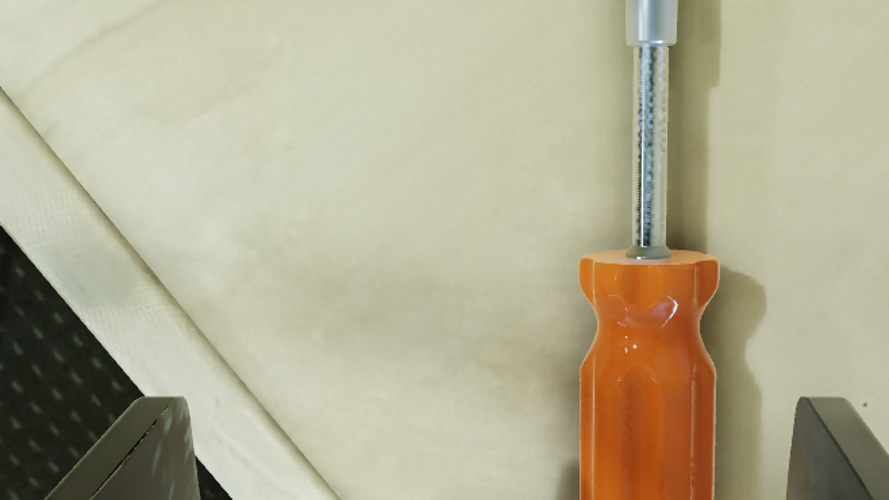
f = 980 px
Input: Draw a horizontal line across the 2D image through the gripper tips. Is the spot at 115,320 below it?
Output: No.
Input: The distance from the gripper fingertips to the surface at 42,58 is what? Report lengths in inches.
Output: About 5.3 inches.
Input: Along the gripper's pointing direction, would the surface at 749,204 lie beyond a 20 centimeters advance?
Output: No.
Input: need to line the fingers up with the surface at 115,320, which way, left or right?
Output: Left.
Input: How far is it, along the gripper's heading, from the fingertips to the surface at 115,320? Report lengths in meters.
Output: About 0.067 meters.
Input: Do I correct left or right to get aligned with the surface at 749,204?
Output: Right.
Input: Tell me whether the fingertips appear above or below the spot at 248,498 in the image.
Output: Above.
